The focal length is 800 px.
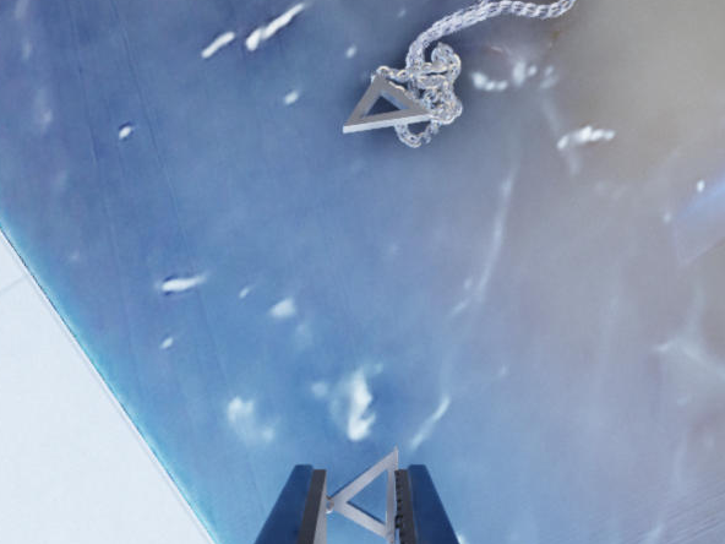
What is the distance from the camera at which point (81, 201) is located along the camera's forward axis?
0.209m

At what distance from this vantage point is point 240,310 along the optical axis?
0.211 metres

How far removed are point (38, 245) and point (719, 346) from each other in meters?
0.180

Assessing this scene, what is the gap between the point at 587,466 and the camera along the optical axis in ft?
0.702

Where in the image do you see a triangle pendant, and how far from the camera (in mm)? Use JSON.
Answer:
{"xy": [379, 527], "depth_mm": 186}

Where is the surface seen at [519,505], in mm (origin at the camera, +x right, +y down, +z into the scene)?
(42, 63, 215)

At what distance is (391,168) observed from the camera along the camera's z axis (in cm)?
20.7

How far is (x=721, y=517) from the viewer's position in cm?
21.5

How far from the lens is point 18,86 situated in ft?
0.676

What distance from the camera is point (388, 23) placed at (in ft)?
0.666

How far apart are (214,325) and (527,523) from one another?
0.099m

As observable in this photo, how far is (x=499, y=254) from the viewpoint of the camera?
0.208 meters

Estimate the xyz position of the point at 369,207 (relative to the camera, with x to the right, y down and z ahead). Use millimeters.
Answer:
(2, -17, 208)

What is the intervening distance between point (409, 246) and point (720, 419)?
95 millimetres

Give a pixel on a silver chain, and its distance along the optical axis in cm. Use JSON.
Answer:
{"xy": [412, 70], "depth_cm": 19.2}

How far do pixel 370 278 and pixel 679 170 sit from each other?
0.084 m
